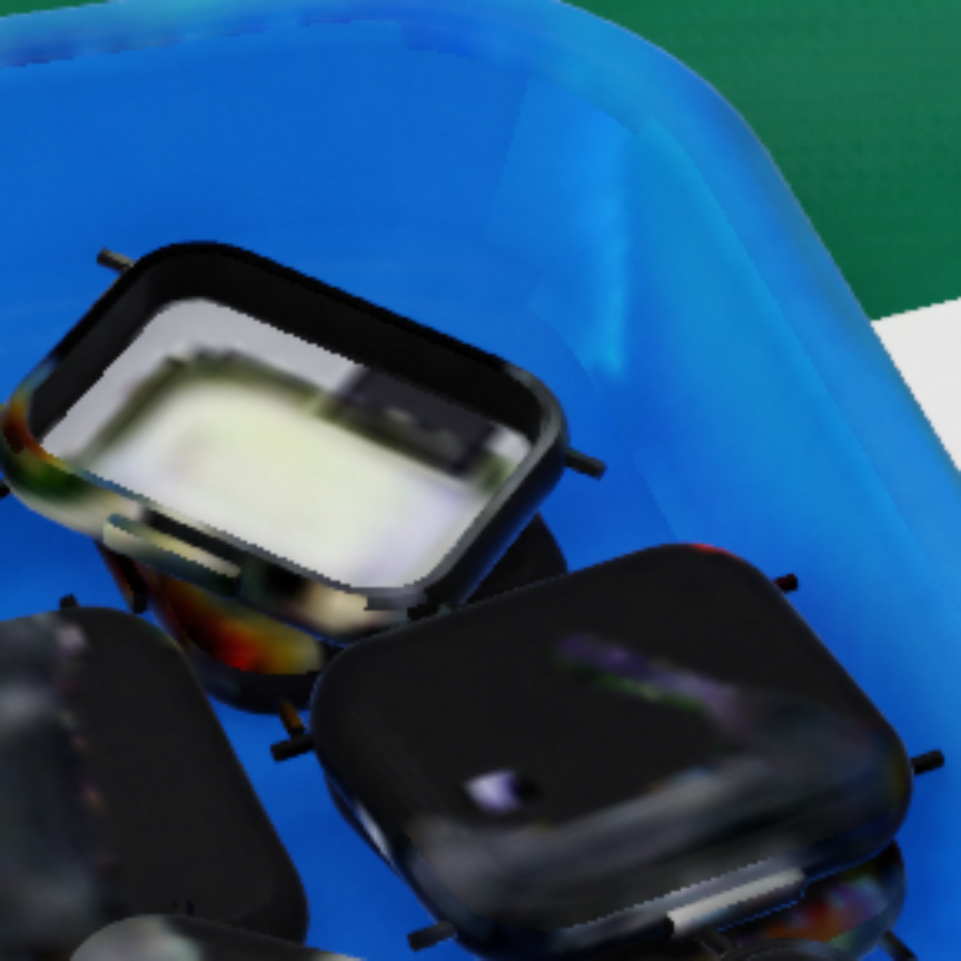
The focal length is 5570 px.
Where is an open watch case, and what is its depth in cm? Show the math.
Pixel: (281, 498)
Endpoints: (54, 346), (513, 542)
Apparent size = sqrt((513 - 54)^2 + (542 - 346)^2) = 499 px
Real size: about 4.4 cm
Depth = focal length * real size / apparent size = 5570 * 4.4 / 499 = 49.1 cm
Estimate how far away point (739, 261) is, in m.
0.487
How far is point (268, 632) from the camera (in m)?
0.466
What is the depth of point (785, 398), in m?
0.479
